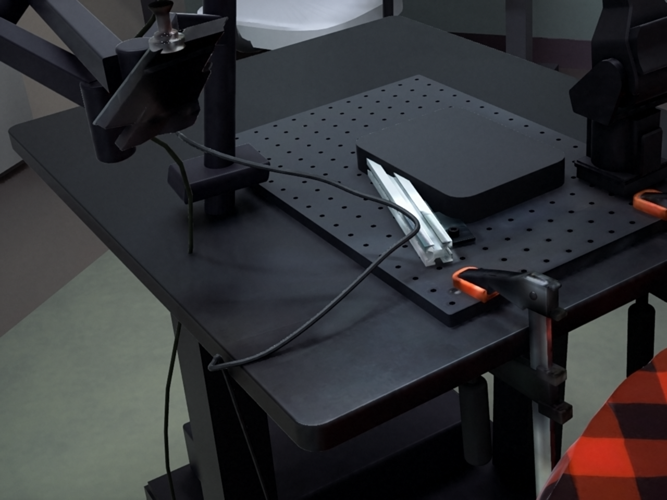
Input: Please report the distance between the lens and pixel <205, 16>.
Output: Around 0.94 meters
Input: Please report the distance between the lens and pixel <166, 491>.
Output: Around 1.66 meters
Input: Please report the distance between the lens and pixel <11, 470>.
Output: Around 1.94 meters
